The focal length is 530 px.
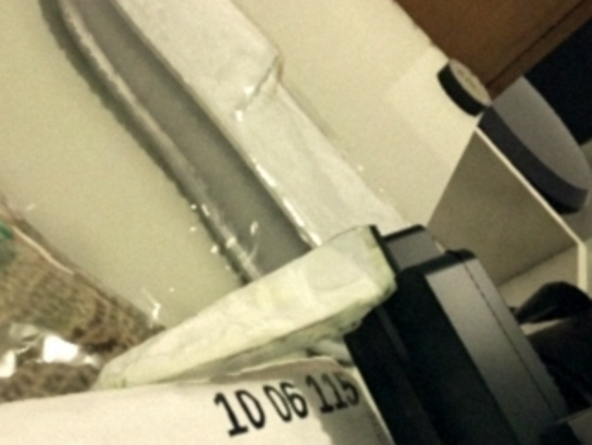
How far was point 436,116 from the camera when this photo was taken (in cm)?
51.9

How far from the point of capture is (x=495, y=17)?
622mm

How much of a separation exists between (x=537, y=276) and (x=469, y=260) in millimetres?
727

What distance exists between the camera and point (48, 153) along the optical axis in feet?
0.68

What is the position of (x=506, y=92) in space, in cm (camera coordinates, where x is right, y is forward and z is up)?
(44.6, 128.4, 26.0)

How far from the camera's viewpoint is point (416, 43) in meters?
0.61

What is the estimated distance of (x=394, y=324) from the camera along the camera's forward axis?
0.435 feet

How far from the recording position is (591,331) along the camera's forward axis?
0.13 metres

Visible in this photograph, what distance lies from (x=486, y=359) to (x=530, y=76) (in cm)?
156.2

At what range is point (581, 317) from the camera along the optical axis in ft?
0.46

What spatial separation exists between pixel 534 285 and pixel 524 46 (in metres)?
0.32

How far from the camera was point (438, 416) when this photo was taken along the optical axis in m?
0.12

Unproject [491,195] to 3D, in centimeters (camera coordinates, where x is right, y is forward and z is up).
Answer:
(26.9, 80.2, 2.4)
